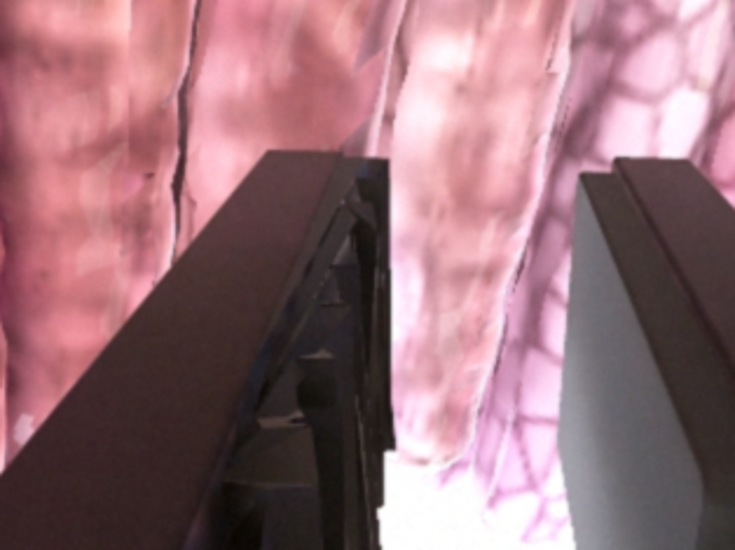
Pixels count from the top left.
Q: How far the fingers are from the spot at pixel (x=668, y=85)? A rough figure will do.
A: 5cm
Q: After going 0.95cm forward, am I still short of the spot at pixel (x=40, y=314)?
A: yes
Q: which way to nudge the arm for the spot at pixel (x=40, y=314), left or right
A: left
